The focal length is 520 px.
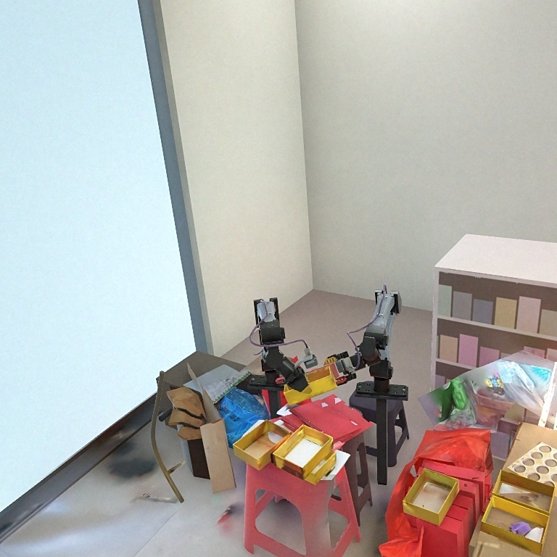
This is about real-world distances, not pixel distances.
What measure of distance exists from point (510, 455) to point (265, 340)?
1054 mm

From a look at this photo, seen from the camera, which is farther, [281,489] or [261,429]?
[261,429]

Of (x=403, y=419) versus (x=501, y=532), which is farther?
(x=403, y=419)

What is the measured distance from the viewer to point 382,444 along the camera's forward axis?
2.187 meters

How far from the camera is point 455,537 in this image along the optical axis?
5.230 feet

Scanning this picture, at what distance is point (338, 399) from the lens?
2068mm

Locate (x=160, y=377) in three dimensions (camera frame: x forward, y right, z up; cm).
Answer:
(211.4, -48.2, -40.5)

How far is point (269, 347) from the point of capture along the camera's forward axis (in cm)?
164.3

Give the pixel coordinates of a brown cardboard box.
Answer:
(221, 455)

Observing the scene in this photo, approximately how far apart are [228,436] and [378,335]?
0.947 m

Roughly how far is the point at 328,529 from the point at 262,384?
637mm

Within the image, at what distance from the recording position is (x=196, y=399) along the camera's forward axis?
97.53 inches

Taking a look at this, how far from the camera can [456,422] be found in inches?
92.24

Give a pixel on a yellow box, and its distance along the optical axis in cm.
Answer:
[441, 487], 176.4 cm

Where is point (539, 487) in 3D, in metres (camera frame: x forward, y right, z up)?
(1.748, 0.884, -0.708)

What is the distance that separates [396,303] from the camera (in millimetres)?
2051

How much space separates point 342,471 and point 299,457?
0.747 ft

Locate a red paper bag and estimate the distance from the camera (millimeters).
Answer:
[332,426], 1879 millimeters

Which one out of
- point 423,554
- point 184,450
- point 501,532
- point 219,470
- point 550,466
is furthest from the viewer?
point 184,450

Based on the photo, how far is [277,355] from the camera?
1.642m
